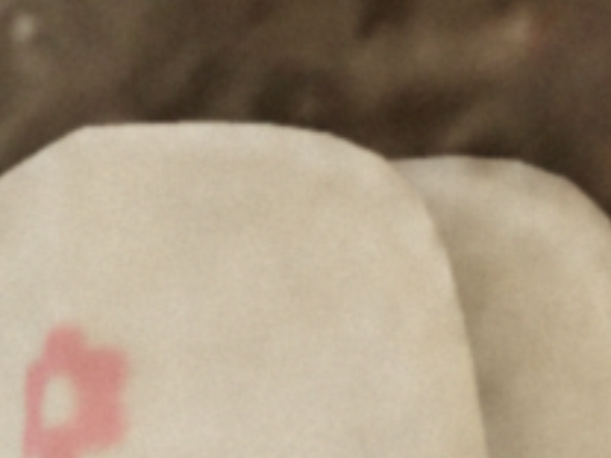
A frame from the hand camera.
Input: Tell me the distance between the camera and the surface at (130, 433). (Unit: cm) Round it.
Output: about 18 centimeters
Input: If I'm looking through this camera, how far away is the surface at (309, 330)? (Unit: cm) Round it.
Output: about 18 centimeters
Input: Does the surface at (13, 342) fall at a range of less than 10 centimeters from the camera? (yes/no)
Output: no
